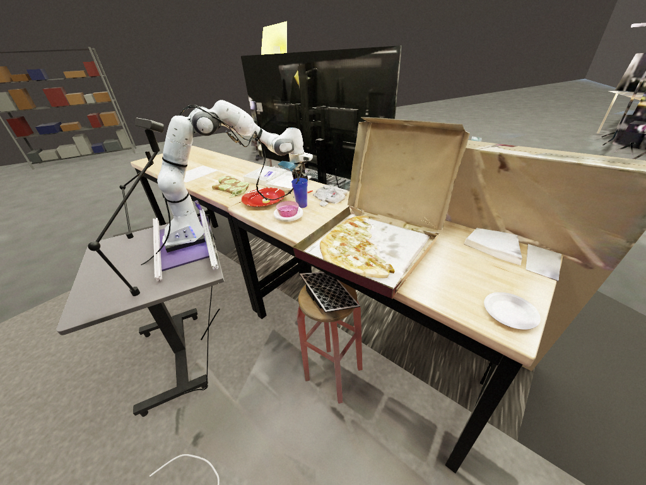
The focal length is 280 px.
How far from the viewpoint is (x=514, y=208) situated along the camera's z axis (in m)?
1.145

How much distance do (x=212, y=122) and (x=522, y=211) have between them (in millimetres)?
1373

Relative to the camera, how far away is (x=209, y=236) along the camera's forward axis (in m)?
1.524

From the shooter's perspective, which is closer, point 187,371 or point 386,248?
point 386,248

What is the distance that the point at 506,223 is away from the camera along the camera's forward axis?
3.962ft

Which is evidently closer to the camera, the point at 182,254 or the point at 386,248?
the point at 386,248

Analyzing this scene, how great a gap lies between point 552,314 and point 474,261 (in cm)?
61.7

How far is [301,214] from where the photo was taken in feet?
4.783

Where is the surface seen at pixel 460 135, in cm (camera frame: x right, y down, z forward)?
(55.3, -43.1, 111.9)

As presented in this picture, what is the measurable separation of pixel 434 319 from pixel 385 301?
0.643ft

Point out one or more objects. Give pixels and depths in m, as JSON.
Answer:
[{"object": "stool", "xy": [306, 310], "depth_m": 1.353}, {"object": "white sheet", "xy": [548, 260], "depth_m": 1.089}, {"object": "black rectangular slab", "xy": [329, 299], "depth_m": 1.342}, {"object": "cardboard pizza box", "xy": [413, 179], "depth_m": 1.279}]

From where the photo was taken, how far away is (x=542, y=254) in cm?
112.3

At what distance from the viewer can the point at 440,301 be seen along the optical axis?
947 mm

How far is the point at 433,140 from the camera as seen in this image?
1184mm

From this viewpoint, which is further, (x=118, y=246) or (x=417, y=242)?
(x=118, y=246)

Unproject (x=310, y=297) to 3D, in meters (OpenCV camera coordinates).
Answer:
(-0.066, 0.282, 1.422)

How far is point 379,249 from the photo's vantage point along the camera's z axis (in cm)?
119.6

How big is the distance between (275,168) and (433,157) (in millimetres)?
1180
